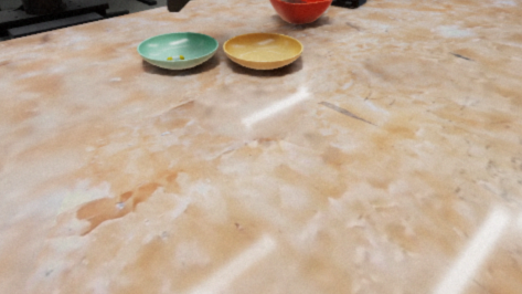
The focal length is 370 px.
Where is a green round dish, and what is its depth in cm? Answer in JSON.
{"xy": [180, 41], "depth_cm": 50.0}
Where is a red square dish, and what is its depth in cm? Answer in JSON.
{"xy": [294, 12], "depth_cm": 56.5}
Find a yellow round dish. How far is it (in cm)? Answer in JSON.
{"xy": [247, 49], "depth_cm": 48.8}
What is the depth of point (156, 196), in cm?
26.4
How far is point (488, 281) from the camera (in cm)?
20.7
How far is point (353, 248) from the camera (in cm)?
22.6
